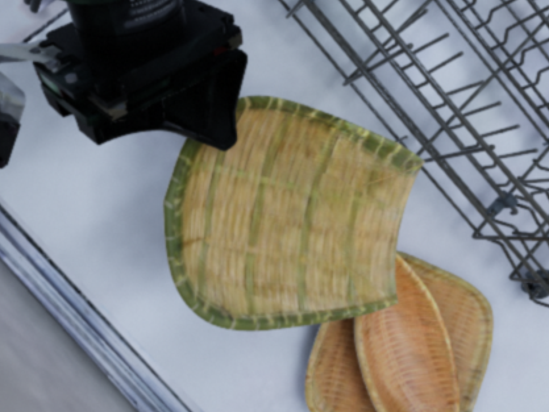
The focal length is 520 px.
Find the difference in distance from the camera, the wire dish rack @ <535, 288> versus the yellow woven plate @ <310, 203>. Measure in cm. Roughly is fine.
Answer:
20 cm.
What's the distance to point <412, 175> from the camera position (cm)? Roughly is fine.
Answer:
44 cm.
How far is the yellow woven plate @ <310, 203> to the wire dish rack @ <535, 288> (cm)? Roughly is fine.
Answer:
35 cm.
